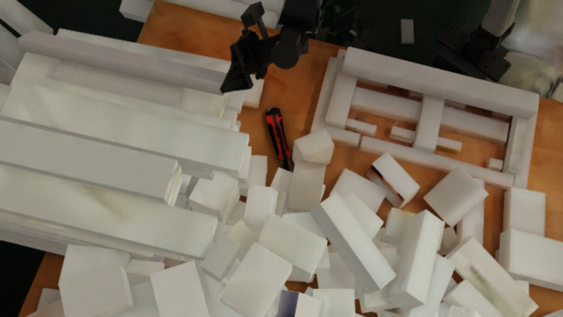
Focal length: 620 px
From where the picture was taken, the surface at x=235, y=105 is about 1.45 metres away.
The range from the camera to the stacked foam bar @ x=97, y=208 is 1.13 metres.
The estimated distance from the long white foam bar @ x=106, y=61 to the loose foam block @ x=115, y=295 is 0.55 metres.
The distance between the camera and the long white foam bar @ x=106, y=61 comes out to 1.37 metres.
